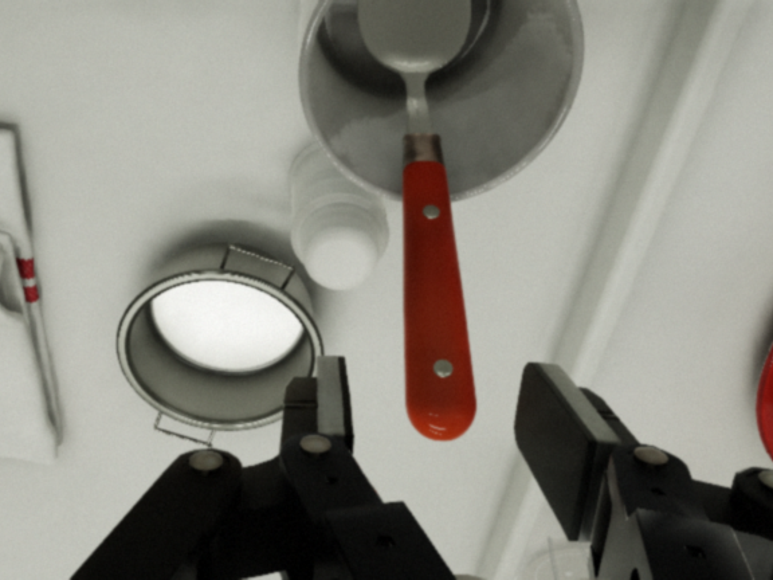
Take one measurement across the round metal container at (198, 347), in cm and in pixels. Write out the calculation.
Actual span ~ 9.8 cm
Opposite edges: (126, 377), (311, 302)
Span in the image = sqrt((311 - 126)**2 + (377 - 302)**2) = 200 px
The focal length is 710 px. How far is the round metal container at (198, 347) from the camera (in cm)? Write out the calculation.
Distance from the camera = focal length * actual span / span in the image = 710 * 9.8 / 200 = 34.8 cm
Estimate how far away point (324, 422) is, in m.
0.134
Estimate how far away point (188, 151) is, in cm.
32.1
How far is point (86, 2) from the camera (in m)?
0.286
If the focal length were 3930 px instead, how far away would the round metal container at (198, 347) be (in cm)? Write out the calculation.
Distance from the camera = focal length * actual span / span in the image = 3930 * 9.8 / 200 = 192.6 cm
